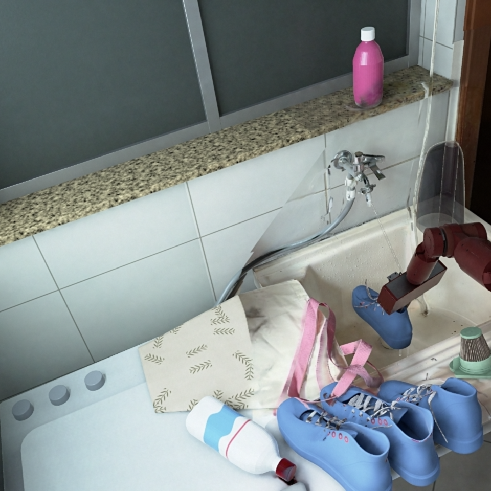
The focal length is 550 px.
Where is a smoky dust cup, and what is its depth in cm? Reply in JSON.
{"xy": [443, 166], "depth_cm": 126.7}
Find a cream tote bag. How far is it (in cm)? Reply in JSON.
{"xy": [280, 355], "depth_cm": 118.0}
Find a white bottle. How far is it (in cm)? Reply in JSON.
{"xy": [258, 455], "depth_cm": 96.0}
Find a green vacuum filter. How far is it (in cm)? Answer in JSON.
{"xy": [486, 365], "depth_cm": 110.1}
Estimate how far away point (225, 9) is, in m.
1.167
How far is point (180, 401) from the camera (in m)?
1.131
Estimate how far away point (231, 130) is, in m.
1.294
